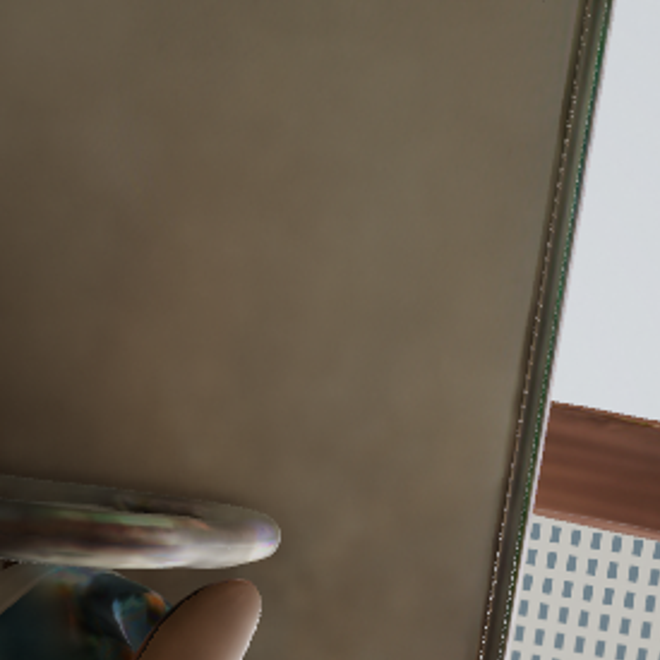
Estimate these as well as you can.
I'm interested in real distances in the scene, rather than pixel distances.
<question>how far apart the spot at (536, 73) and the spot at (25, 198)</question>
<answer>Around 11.8 inches</answer>
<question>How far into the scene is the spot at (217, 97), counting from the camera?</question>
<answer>Around 22.0 inches</answer>
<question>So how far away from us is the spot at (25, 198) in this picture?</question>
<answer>Around 22.8 inches</answer>
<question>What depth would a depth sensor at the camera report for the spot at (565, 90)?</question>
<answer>Around 20.1 inches</answer>
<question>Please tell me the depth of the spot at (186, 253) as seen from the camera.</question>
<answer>Around 21.5 inches</answer>
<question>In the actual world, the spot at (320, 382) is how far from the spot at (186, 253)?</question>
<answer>Around 4.3 inches</answer>
